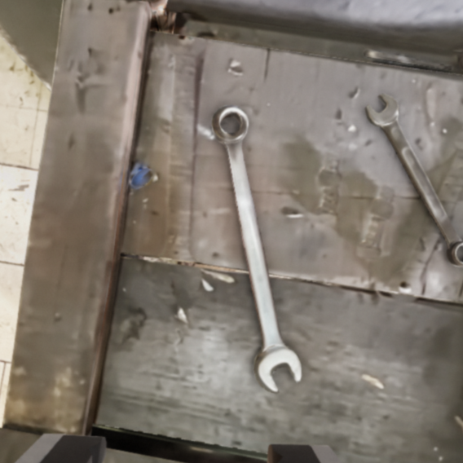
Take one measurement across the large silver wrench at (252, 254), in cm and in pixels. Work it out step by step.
Actual size ≈ 22.8 cm
Opposite edges: (220, 107), (277, 368)
Size in the image = sqrt((277 - 220)^2 + (368 - 107)^2) = 267 px
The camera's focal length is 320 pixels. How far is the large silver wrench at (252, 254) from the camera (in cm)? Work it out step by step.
Depth = focal length * actual size / size in the image = 320 * 22.8 / 267 = 27.3 cm
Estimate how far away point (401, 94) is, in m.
0.286
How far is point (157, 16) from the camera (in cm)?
27.9
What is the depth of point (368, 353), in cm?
27.9
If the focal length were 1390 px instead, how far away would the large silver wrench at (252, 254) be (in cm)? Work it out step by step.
Depth = focal length * actual size / size in the image = 1390 * 22.8 / 267 = 118.7 cm
